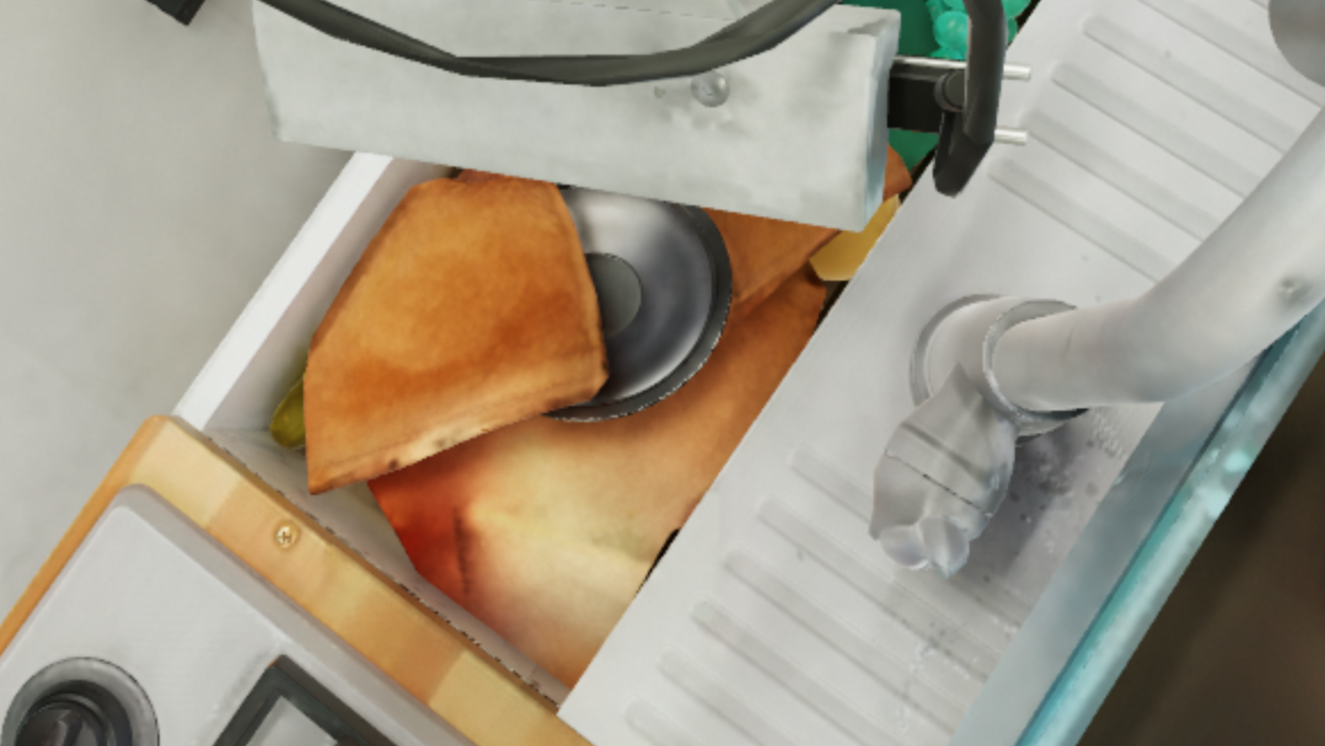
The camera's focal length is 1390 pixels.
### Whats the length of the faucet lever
Around 4.8 centimeters

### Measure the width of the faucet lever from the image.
Around 3.2 centimeters

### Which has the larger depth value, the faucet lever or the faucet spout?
The faucet lever

